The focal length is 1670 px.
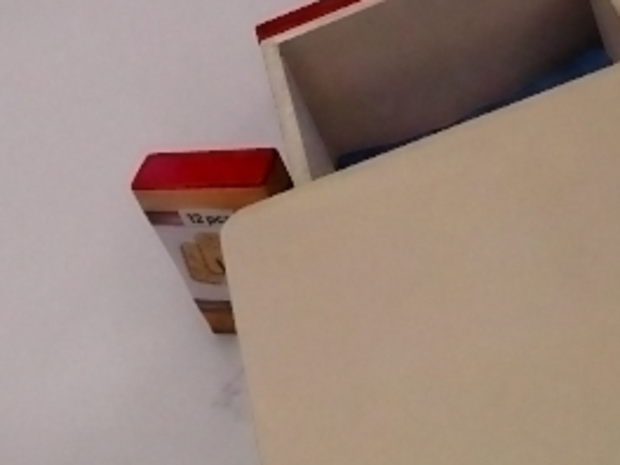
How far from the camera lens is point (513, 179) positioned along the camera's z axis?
43.9 cm

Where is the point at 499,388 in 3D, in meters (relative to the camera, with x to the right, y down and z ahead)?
(0.044, 0.036, 0.390)

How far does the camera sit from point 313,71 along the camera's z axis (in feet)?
1.84

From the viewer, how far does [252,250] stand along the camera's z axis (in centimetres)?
45.5

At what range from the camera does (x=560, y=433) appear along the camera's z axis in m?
0.38

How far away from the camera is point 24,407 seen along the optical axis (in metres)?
0.60

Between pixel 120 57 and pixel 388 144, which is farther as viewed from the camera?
pixel 120 57

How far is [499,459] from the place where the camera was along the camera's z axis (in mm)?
375

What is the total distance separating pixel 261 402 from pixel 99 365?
0.663ft

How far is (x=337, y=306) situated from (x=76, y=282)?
0.24 meters

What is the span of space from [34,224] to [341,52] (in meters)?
0.18

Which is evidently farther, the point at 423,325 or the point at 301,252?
the point at 301,252

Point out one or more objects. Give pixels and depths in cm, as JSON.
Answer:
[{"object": "drawer", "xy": [433, 15], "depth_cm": 55.4}]

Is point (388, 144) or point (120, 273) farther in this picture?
point (120, 273)

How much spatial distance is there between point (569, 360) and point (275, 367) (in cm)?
7.5

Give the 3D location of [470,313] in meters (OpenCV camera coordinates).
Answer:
(0.039, 0.020, 0.410)

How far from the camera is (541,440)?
14.77 inches

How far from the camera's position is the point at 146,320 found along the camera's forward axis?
0.61 m
